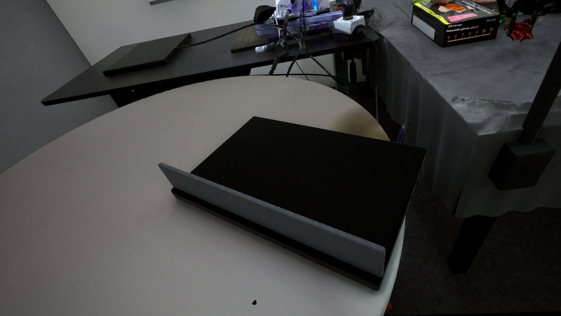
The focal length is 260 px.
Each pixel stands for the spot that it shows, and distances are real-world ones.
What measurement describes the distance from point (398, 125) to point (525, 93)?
118.6cm

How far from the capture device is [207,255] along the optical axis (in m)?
0.37

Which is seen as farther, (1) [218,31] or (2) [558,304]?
(1) [218,31]

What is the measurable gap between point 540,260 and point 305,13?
1.21 m

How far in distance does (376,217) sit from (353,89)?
1.80 metres

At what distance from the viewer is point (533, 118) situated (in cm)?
36.8

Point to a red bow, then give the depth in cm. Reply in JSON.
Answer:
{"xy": [521, 34], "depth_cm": 52.5}

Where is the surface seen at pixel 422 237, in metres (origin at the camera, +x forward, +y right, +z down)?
(1.022, 0.582, 0.325)

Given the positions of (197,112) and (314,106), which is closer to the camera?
(314,106)

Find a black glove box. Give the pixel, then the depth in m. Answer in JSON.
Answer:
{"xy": [432, 19], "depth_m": 0.691}

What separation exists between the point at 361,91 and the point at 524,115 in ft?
5.43

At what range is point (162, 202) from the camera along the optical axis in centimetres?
47.5

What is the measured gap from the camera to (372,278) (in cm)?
27.1

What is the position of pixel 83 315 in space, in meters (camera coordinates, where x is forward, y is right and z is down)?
(0.346, -0.249, 0.199)

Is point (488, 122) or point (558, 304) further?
point (558, 304)

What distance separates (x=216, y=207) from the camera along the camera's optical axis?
1.315 ft

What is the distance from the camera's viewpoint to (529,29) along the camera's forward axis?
520mm

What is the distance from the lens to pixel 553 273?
0.82 m

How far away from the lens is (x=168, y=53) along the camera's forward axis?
104.6 cm
